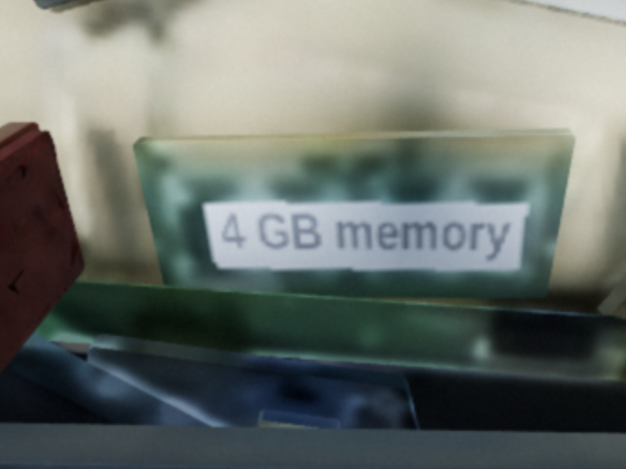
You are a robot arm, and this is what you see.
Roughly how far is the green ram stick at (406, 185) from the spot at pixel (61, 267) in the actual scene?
The actual distance between the green ram stick at (406, 185) and the spot at pixel (61, 267) is close to 5.1 cm.
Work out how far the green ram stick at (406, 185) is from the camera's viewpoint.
The distance from the camera to the green ram stick at (406, 185) is 9.5 cm.
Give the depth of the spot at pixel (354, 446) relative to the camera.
The spot at pixel (354, 446) appears at a camera distance of 8.3 cm.
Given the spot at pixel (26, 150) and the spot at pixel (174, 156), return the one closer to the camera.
Between the spot at pixel (26, 150) and the spot at pixel (174, 156), the one that comes first in depth is the spot at pixel (26, 150).
